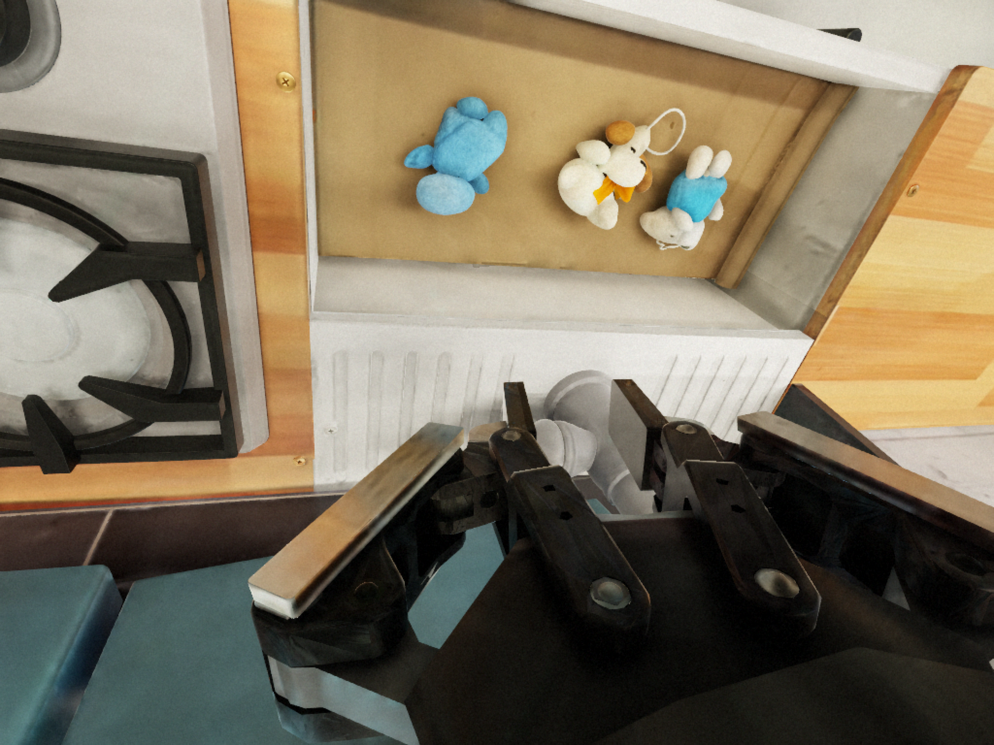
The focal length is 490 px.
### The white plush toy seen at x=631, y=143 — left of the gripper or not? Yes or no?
no

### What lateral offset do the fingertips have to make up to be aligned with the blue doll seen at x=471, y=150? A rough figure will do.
3cm left

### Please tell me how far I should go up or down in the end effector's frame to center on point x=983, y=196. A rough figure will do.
7cm up

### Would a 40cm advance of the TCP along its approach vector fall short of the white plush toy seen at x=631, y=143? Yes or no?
no

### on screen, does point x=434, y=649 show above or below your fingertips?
below

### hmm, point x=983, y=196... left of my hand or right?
right

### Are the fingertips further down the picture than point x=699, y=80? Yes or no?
yes

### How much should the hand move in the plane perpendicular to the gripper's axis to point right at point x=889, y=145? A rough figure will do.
22cm right, 9cm up

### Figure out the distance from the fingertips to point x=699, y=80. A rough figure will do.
25cm

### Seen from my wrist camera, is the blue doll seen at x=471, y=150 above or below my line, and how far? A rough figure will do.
9cm up

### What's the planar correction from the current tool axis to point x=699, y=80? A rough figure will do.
11cm right, 13cm up

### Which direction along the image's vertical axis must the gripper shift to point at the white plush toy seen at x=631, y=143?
up

